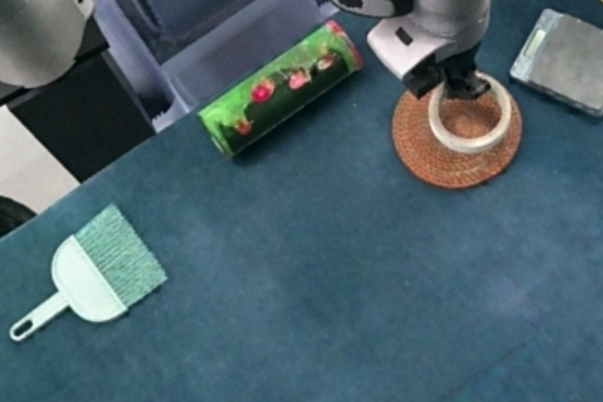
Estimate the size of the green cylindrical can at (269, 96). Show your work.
True size ≈ 20.6 cm
Edge pixels: (212, 137), (350, 40)
Size in the image = √((350 − 212)² + (137 − 40)²) = 169 px
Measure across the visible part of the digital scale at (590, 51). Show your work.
True size ≈ 10.5 cm
Edge pixels: (556, 98), (590, 24)
Size in the image = √((590 − 556)² + (98 − 24)²) = 81 px
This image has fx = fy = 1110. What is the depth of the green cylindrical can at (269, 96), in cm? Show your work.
Distance = focal length × true size ÷ size in the image = 1110 × 20.6 ÷ 169 = 135.3 cm
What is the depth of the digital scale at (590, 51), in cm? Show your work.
Distance = focal length × true size ÷ size in the image = 1110 × 10.5 ÷ 81 = 143.9 cm
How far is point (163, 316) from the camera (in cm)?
134.4
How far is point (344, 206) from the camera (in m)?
1.365
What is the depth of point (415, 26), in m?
1.147
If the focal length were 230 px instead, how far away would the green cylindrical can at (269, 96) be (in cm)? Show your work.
Distance = focal length × true size ÷ size in the image = 230 × 20.6 ÷ 169 = 28.0 cm
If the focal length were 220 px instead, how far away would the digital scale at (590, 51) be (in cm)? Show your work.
Distance = focal length × true size ÷ size in the image = 220 × 10.5 ÷ 81 = 28.5 cm
